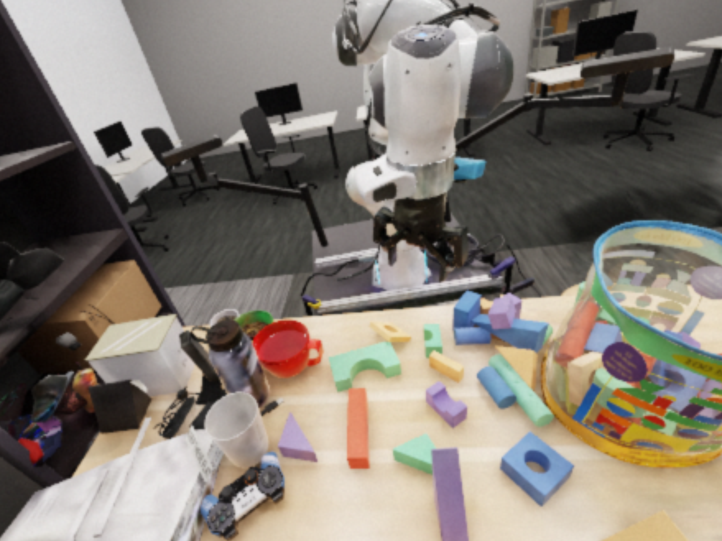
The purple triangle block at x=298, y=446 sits 67 cm from the camera.
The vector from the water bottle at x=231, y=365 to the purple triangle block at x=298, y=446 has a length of 20 cm.
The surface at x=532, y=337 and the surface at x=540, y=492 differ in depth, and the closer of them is the surface at x=540, y=492.
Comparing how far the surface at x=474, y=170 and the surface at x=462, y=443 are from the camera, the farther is the surface at x=462, y=443.
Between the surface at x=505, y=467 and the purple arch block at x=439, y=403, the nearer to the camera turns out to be the surface at x=505, y=467.
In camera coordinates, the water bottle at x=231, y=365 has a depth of 70 cm.
